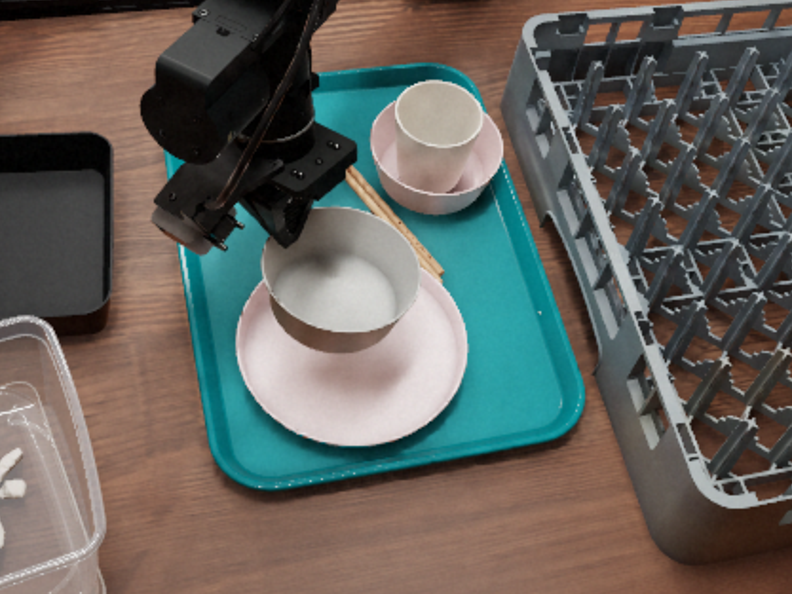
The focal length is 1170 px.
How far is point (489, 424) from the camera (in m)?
0.93
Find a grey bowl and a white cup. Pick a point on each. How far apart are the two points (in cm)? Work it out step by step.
Grey bowl: at (373, 281), depth ≈ 91.8 cm
White cup: at (452, 120), depth ≈ 105.1 cm
Offset in the image plane ≈ 15.3 cm
Depth offset = 105.1 - 91.8 = 13.3 cm
Distance = sqrt(offset in the image plane^2 + depth offset^2) = sqrt(15.3^2 + 13.3^2) = 20.3 cm
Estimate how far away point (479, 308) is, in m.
0.99
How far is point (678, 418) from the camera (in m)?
0.85
